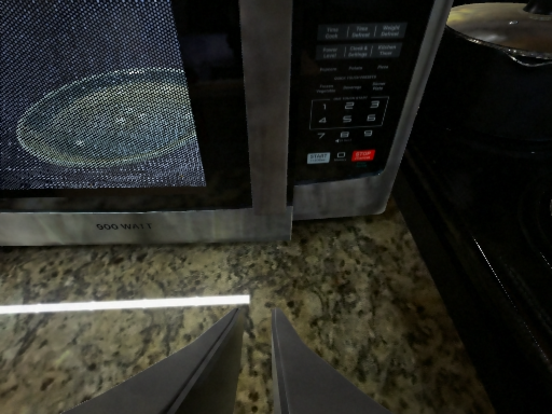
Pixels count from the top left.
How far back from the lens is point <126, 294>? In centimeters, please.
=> 29.8
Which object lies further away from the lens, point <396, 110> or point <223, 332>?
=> point <396, 110>
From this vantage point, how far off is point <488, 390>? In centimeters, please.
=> 24.0
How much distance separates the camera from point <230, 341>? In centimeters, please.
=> 8.1
